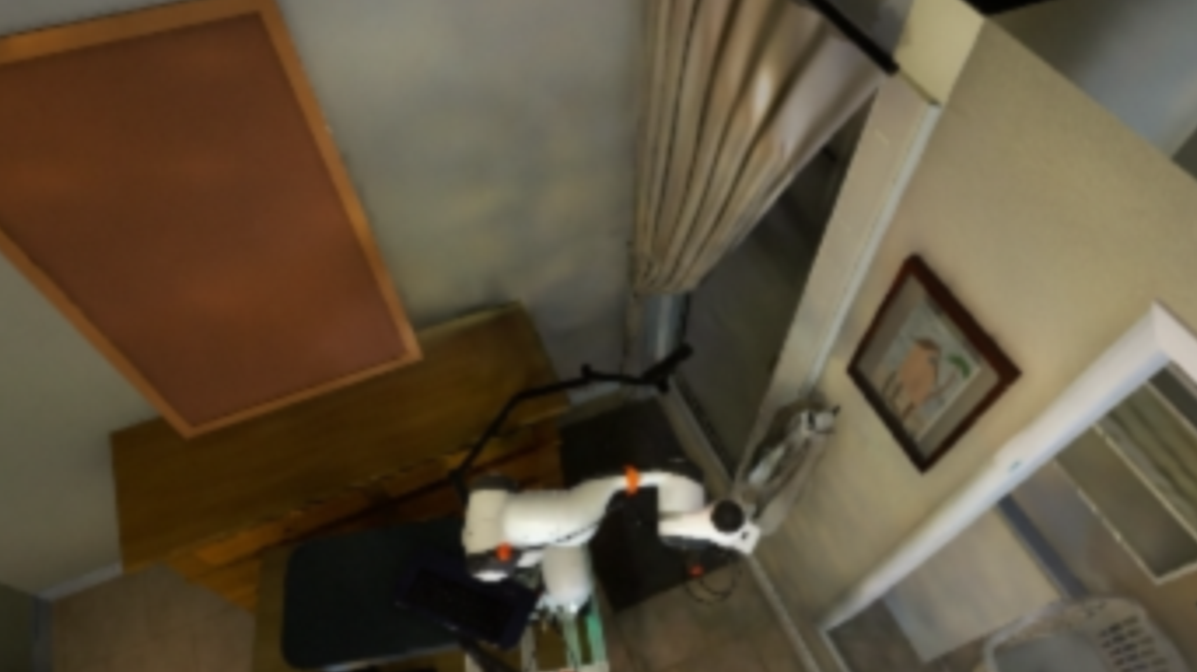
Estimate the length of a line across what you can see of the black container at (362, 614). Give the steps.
Actual size ≈ 35.9 cm
Opposite edges: (363, 532), (385, 660)
Size in pixels = √((385 − 363)² + (660 − 532)²) = 130 px
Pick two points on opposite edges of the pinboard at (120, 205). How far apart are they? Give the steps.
Actual size ≈ 114.0 cm
Opposite edges: (47, 28), (213, 430)
Size in pixels = √((213 − 47)² + (430 − 28)²) = 435 px
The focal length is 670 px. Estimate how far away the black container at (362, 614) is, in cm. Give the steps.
Distance = focal length × actual size / size in pixels = 670 × 35.9 / 130 = 185.0 cm
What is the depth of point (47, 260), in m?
1.551
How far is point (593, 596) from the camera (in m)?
1.973
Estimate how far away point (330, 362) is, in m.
2.113
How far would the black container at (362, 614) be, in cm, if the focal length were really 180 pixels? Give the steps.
Distance = focal length × actual size / size in pixels = 180 × 35.9 / 130 = 49.7 cm
